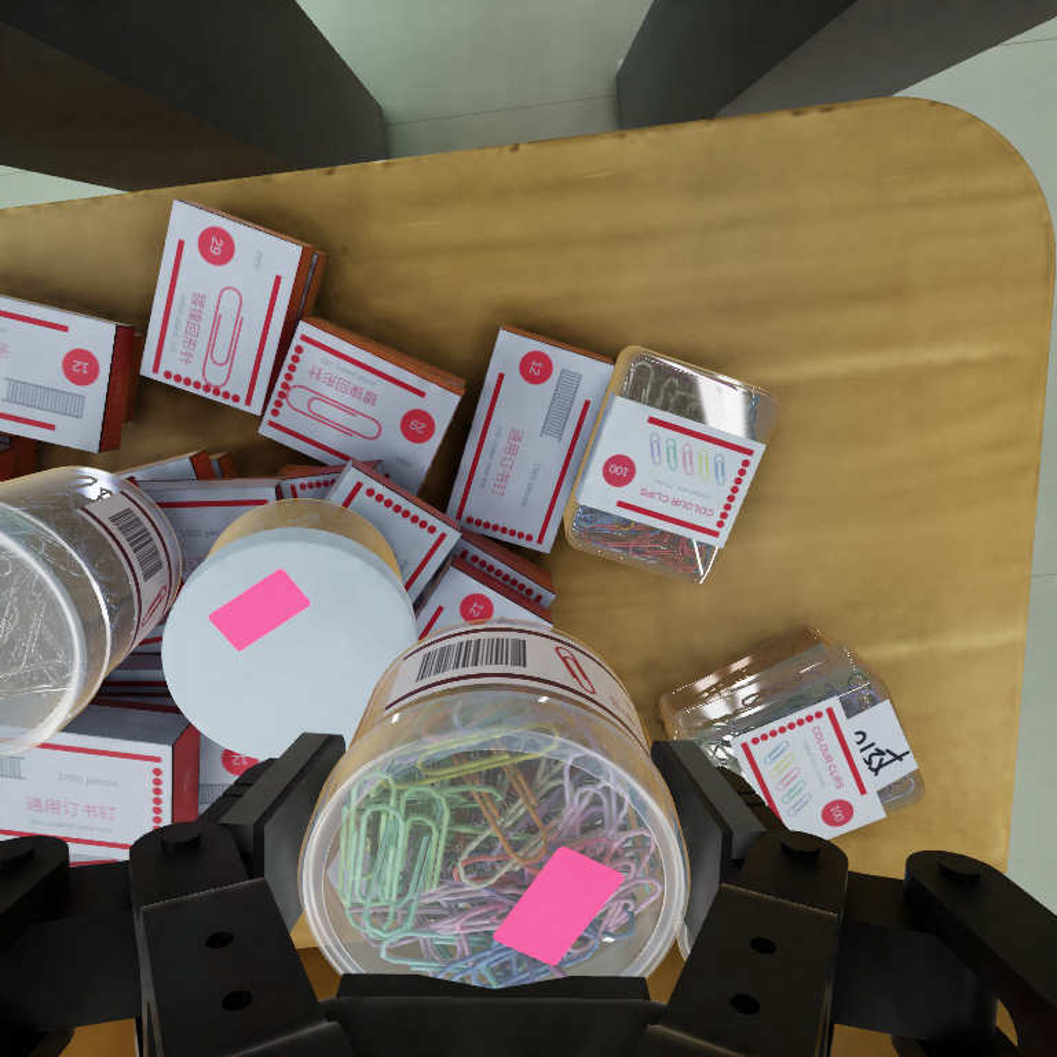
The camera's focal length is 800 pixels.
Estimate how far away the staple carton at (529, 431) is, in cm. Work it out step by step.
True size ≈ 6.9 cm
Edge pixels: (496, 537), (559, 341)
Apparent size = √((559 - 496)² + (537 - 341)²) = 206 px
Distance from the camera = focal length × true size / apparent size = 800 × 6.9 / 206 = 26.8 cm
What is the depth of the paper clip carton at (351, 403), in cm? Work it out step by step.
True size ≈ 5.2 cm
Edge pixels: (281, 372), (440, 444)
Apparent size = √((440 - 281)² + (444 - 372)²) = 175 px
Distance from the camera = focal length × true size / apparent size = 800 × 5.2 / 175 = 23.8 cm
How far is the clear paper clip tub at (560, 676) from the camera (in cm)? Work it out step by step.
True size ≈ 4.5 cm
Edge pixels: (378, 681), (626, 691)
Apparent size = √((626 - 378)² + (691 - 681)²) = 248 px
Distance from the camera = focal length × true size / apparent size = 800 × 4.5 / 248 = 14.5 cm
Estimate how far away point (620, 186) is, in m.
0.252
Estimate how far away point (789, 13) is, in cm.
43.3
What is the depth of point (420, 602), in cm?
26.4
